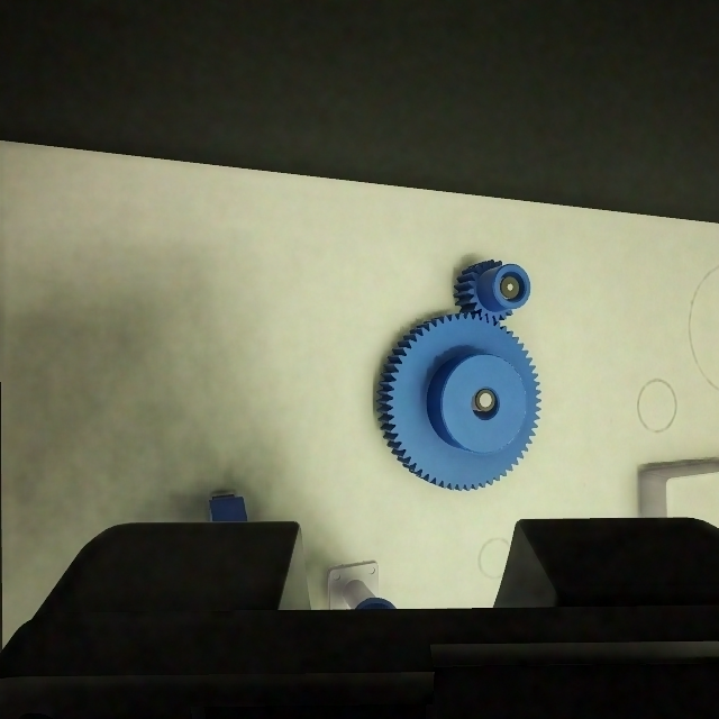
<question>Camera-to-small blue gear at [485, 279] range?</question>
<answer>6.9 in</answer>
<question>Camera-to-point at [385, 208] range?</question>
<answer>7.0 in</answer>
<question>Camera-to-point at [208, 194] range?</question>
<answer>6.2 in</answer>
